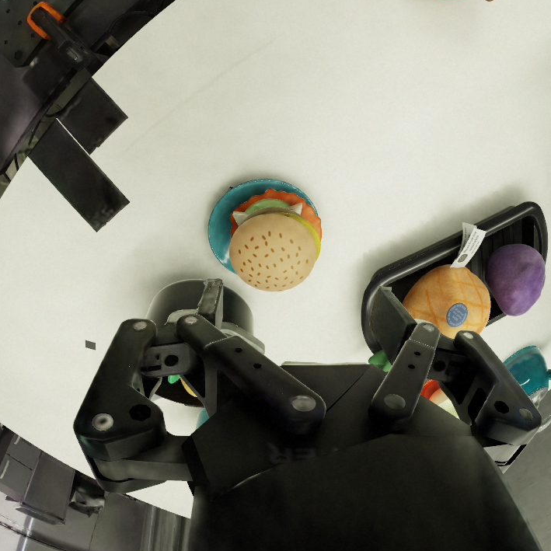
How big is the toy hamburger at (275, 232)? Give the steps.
Physical size: about 8.1 cm
Edges: (274, 292), (276, 191)
Size in pixels = sqrt((276 - 274)^2 + (292 - 191)^2) = 101 px
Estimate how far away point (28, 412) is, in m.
0.511
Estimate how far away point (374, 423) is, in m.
0.074
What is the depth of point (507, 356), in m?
0.388
